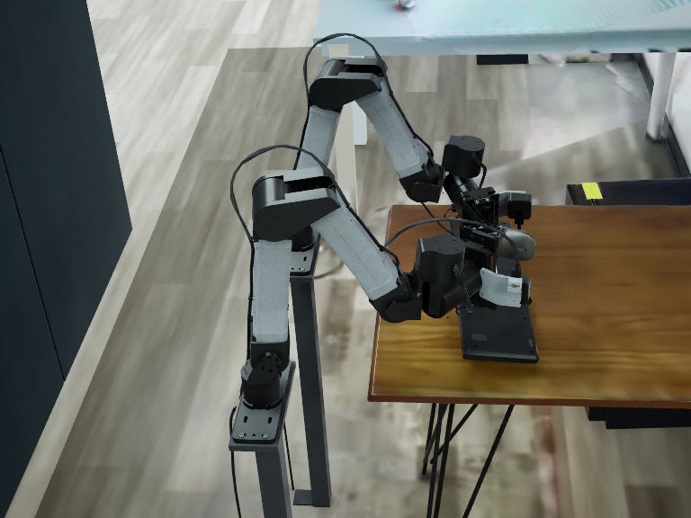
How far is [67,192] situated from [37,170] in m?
0.223

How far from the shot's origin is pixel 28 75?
269.0cm

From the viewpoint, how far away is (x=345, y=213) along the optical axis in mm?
1521

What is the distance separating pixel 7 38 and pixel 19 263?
1.836 ft

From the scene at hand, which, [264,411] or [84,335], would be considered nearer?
[264,411]

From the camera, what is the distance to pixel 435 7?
310.7cm

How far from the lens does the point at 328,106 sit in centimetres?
186.8

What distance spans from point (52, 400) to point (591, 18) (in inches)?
73.02

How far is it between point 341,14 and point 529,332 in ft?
5.161

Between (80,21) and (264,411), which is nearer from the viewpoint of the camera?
(264,411)

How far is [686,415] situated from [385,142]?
49.12 inches

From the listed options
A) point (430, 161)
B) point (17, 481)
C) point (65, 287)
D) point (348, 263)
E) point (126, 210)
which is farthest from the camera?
point (126, 210)

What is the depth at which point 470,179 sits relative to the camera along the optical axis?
193.1 cm

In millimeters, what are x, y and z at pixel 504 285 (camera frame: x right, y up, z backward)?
(252, -42, -1657)

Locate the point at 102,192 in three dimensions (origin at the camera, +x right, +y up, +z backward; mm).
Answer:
(-764, 208, -3273)

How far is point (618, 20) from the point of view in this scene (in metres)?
2.960

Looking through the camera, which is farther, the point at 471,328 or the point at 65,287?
the point at 65,287

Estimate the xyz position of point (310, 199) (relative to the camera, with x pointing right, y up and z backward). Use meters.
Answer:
(-0.049, 0.085, -1.477)

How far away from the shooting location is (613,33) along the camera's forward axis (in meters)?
2.899

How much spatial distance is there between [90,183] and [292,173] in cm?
176.6

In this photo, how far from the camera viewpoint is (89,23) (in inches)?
124.34

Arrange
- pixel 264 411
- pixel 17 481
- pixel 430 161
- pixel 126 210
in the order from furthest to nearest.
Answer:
1. pixel 126 210
2. pixel 17 481
3. pixel 430 161
4. pixel 264 411

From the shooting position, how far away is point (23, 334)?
2.659 meters
